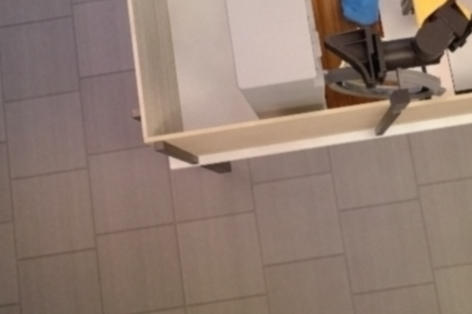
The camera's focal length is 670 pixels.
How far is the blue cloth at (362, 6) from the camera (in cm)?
171.2
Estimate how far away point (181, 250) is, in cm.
250.5
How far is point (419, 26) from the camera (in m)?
1.596
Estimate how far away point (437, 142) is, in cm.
252.5
